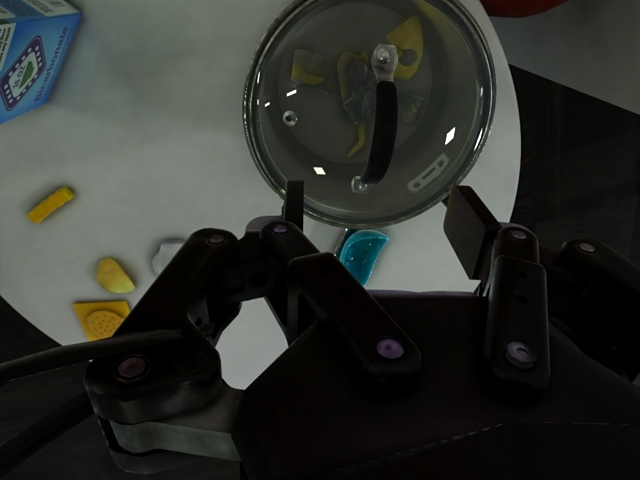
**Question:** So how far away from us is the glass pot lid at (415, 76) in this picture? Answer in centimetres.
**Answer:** 25.7 cm.

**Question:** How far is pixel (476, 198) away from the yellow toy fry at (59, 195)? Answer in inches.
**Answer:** 15.9 in.

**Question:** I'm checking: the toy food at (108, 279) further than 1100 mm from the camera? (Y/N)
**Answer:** N.

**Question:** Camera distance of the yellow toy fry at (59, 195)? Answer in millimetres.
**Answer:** 402 mm.

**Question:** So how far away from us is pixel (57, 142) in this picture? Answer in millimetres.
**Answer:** 385 mm.

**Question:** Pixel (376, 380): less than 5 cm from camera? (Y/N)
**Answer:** N.

